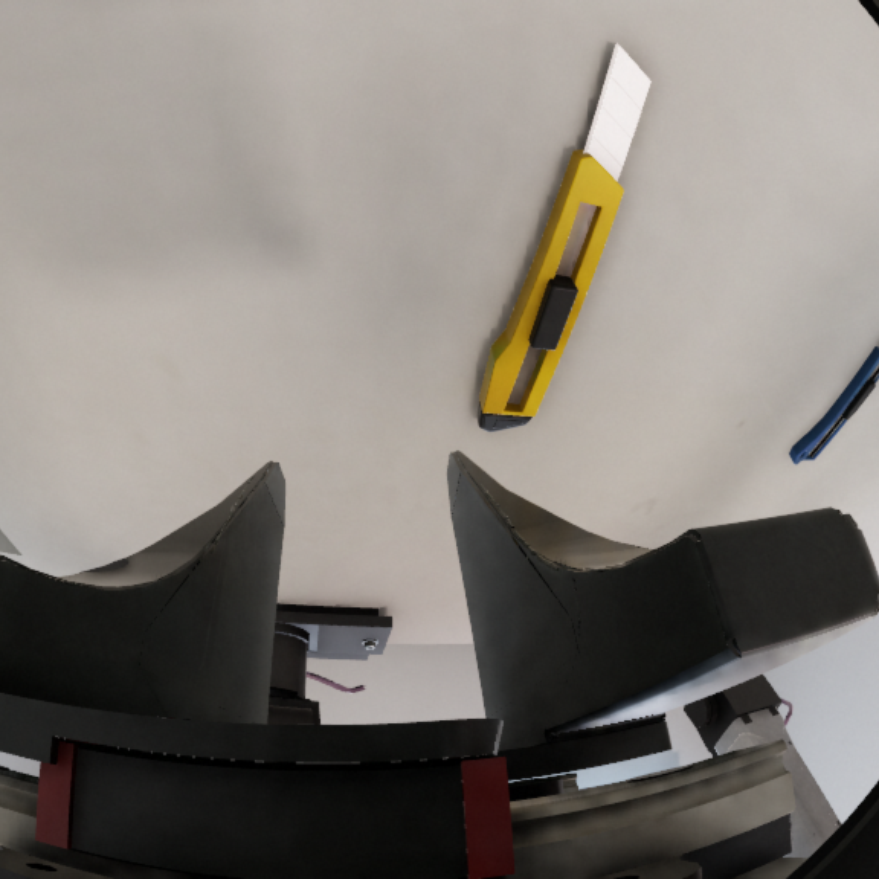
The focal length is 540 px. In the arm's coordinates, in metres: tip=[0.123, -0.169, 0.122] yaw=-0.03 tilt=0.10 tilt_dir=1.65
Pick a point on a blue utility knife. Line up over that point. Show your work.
Blue utility knife: pixel (875, 363)
Spot straight below the gripper: (362, 257)
Offset right in the image ≈ 0.327 m
Offset up in the image ≈ -0.050 m
Image right, in the arm's axes = (cos(yaw), sin(yaw)) = (cos(-0.03), sin(-0.03)) = (1.000, -0.030)
Image up, in the arm's axes = (-sin(yaw), cos(yaw)) = (0.030, 1.000)
Move = offset right × image right + offset up × image up = 0.327 × (1.000, -0.030) + (-0.050) × (0.030, 1.000) = (0.326, -0.060) m
Goal = tip + move = (0.123, -0.169) + (0.326, -0.060) = (0.449, -0.229) m
Distance to move = √(0.326² + (-0.060)²) = 0.331 m
Lined up to begin with (within 0.02 m)? 0.331 ≥ 0.02, so no
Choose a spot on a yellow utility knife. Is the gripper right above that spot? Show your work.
Yellow utility knife: pixel (574, 208)
Spot straight below the gripper: (362, 257)
Offset right in the image ≈ 0.084 m
Offset up in the image ≈ 0.028 m
Image right, in the arm's axes = (cos(yaw), sin(yaw)) = (cos(-0.03), sin(-0.03)) = (1.000, -0.030)
Image up, in the arm's axes = (-sin(yaw), cos(yaw)) = (0.030, 1.000)
Move = offset right × image right + offset up × image up = 0.084 × (1.000, -0.030) + 0.028 × (0.030, 1.000) = (0.085, 0.025) m
Goal = tip + move = (0.123, -0.169) + (0.085, 0.025) = (0.208, -0.144) m
Distance to move = √(0.085² + 0.025²) = 0.089 m
Lined up (within 0.02 m)? 0.089 ≥ 0.02, so no
